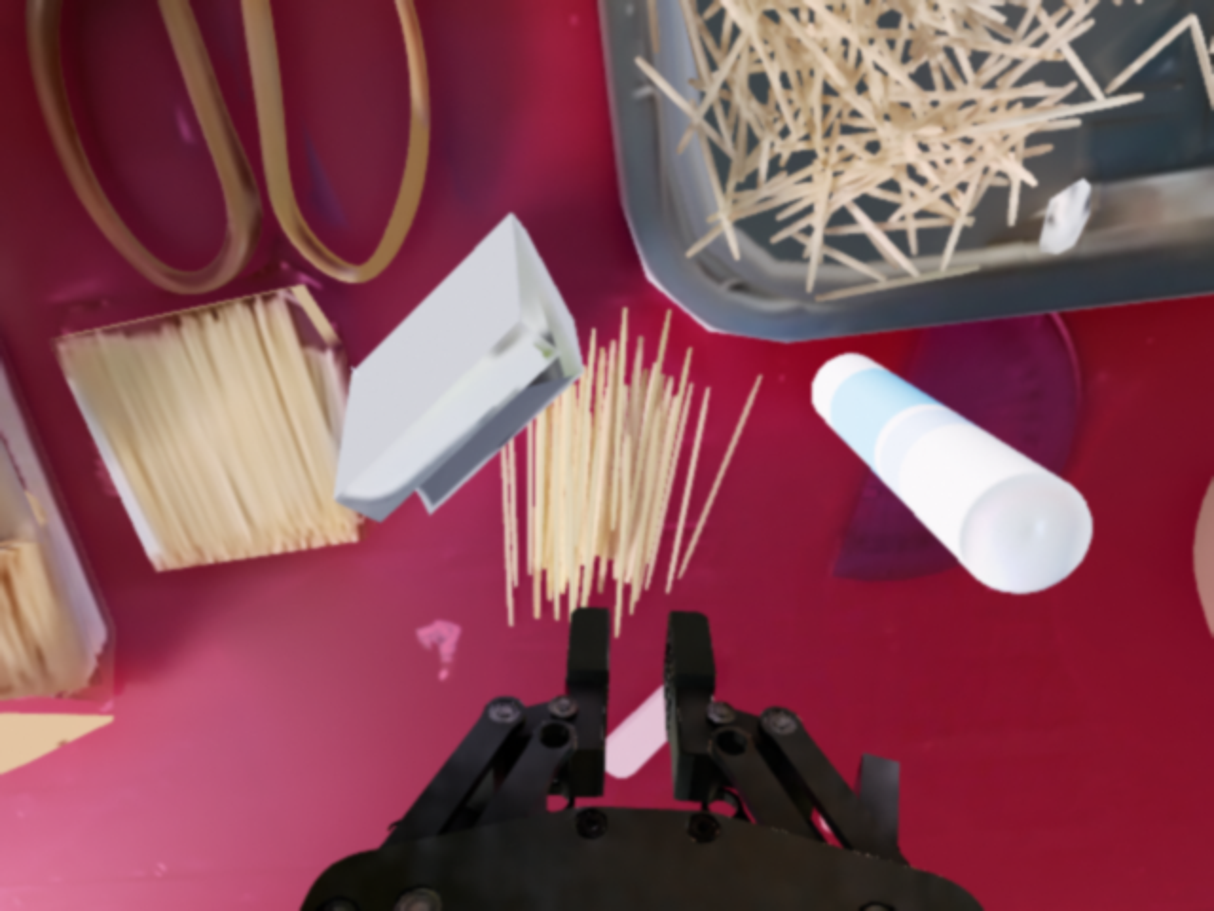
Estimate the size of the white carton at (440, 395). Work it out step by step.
Real size ≈ 5.1 cm
Edges: (334, 498), (555, 285)
Size in the image = √((555 - 334)² + (498 - 285)²) = 307 px
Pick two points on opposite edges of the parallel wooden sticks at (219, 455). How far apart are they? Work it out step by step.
Real size ≈ 7.1 cm
Edges: (188, 309), (241, 557)
Size in the image = √((241 - 188)² + (557 - 309)²) = 254 px
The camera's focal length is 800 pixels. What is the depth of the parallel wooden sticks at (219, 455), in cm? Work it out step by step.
Distance from the camera = focal length × real size / size in the image = 800 × 7.1 / 254 = 22.4 cm
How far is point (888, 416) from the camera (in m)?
0.173
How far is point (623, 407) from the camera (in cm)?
22.7
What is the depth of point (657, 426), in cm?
22.8
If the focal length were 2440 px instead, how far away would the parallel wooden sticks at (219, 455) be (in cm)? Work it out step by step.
Distance from the camera = focal length × real size / size in the image = 2440 × 7.1 / 254 = 68.2 cm
